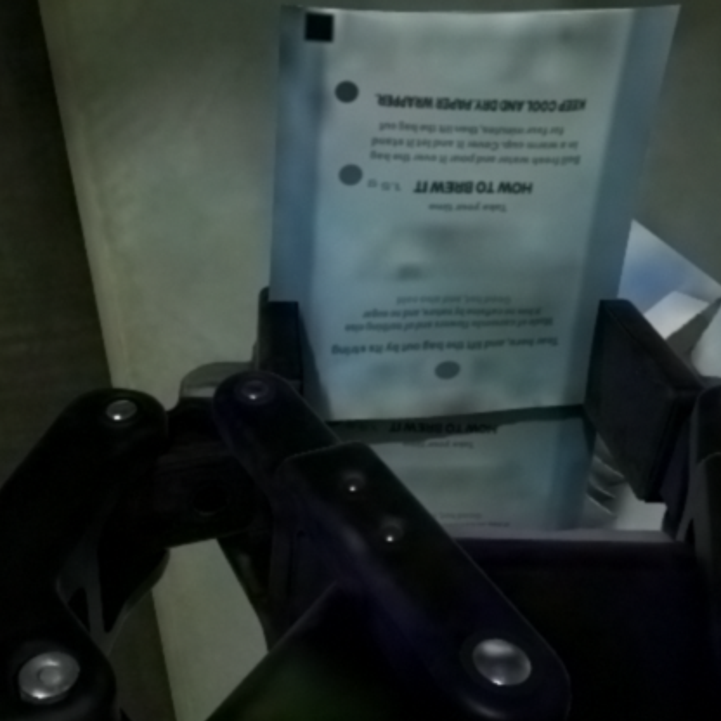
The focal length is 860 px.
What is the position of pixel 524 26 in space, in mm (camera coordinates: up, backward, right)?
(55, -140, 26)

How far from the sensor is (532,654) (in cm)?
7.6

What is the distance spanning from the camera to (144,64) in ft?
0.871

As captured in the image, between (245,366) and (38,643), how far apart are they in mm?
65

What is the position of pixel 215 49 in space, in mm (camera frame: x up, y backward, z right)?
(99, -266, -47)

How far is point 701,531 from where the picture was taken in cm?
10.0

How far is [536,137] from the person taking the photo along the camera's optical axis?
14.9 cm

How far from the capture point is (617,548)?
101 millimetres

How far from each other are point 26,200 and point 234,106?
0.506m

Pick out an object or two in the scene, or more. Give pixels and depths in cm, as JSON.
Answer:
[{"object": "tea sachet", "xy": [474, 170], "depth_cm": 15.0}]

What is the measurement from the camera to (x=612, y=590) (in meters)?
0.095

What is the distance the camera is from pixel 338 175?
147 mm

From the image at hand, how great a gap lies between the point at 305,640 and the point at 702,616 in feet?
0.131

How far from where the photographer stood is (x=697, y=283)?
240 millimetres
